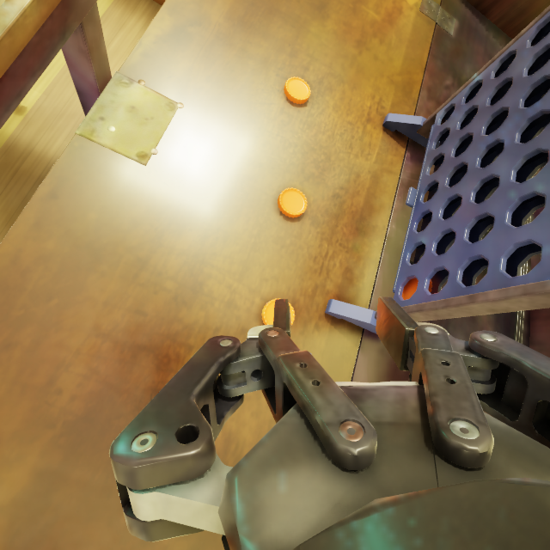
[request] Need depth of the spot at pixel (443, 482) from the camera. Answer in a sentence.
[reply] The z-distance from the camera to the spot at pixel (443, 482) is 2.5 in.
[request] What is the distance between the camera and the spot at pixel (53, 508)? Answer in a sentence.
[reply] From where the picture was taken, the spot at pixel (53, 508) is about 8.6 in away.
[request] Looking at this photo, what's the depth of the spot at pixel (326, 33)? Answer in a sentence.
[reply] The scene depth at the spot at pixel (326, 33) is 15.8 in.
[request] Quick one: the spot at pixel (95, 219) nearer the lens than the spot at pixel (212, 353)? (yes/no)
[reply] no
